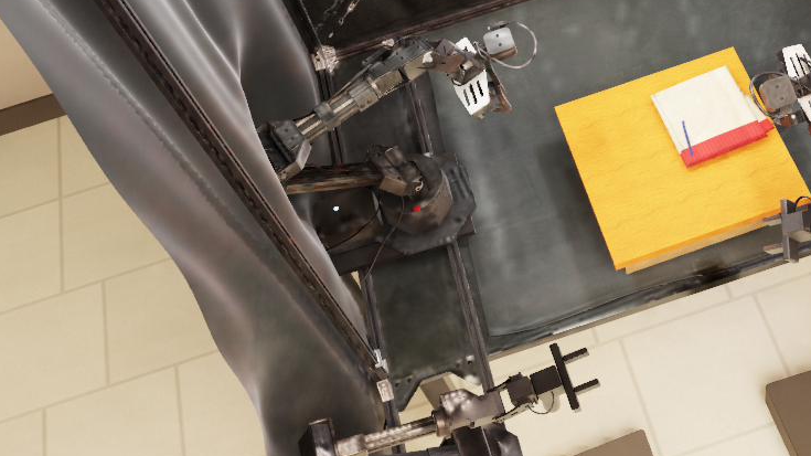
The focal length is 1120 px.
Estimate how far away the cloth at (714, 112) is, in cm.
208.9
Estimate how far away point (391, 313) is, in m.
2.012
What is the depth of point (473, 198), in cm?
208.4
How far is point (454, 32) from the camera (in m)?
2.368
